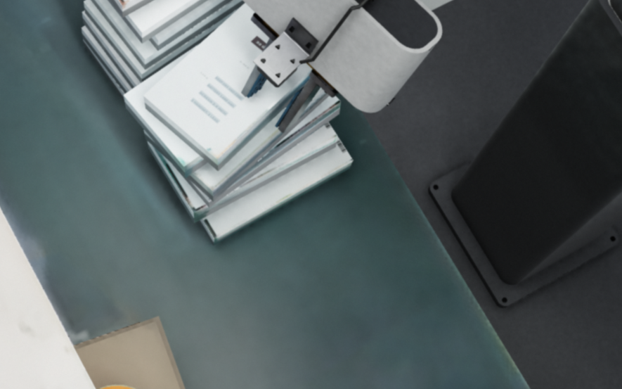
> What's the camera's distance to the spot at pixel (311,65)? Answer in feet. Just the number.
3.5
> Give me the range from the camera to the spot at pixel (62,380). Answer in feet. Just the number.
2.7
> Is it the case that the spot at pixel (613,343) lies farther from the camera than the spot at pixel (609,157)? Return a boolean.
True
> Is distance camera to the spot at pixel (190,89) smaller than 7 feet? Return a boolean.
True
> How far does the camera sit from the spot at pixel (544,221)? Answer in feet. Just the number.
4.7
